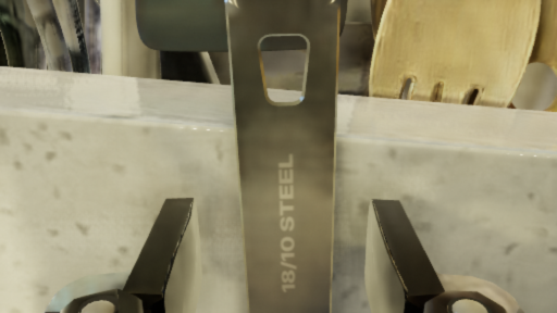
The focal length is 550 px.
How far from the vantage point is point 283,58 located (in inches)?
10.03

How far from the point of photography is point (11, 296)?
0.448 feet

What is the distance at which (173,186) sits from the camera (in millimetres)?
126

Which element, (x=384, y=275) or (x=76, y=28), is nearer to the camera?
(x=384, y=275)

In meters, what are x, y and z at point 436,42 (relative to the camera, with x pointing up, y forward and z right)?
(0.043, 0.207, 0.060)

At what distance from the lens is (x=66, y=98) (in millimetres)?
130

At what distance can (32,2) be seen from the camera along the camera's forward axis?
0.219m

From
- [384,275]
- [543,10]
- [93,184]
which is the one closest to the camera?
[384,275]

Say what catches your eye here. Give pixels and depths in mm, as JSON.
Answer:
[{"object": "steel ladle", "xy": [281, 243], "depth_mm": 128}]

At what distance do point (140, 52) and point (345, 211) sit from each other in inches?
5.83

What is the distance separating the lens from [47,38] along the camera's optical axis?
0.743ft

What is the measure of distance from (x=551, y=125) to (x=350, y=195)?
0.060 meters

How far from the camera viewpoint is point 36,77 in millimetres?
144

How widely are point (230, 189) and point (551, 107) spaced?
15.5cm

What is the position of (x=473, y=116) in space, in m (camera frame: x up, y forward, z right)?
(0.011, 0.145, 0.052)

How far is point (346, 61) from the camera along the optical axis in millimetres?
259

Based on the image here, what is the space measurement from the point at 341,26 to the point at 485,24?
0.181 feet

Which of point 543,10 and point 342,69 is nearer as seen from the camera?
point 543,10
